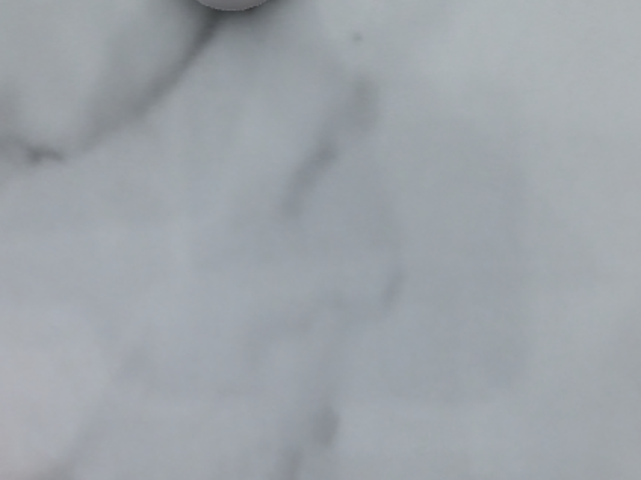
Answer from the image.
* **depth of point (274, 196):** 25.2 cm
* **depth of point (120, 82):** 26.1 cm
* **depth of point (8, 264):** 25.4 cm
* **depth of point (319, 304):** 24.6 cm
